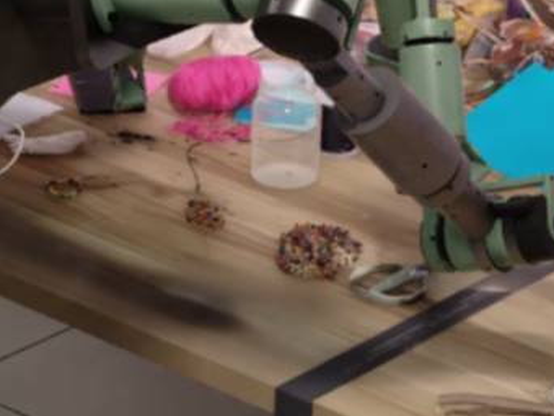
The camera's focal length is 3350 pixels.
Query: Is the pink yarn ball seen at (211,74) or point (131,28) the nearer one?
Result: point (131,28)
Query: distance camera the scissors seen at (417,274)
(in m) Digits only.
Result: 3.61
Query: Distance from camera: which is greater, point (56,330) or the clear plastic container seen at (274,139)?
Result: point (56,330)
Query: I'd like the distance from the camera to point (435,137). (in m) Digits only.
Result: 3.14
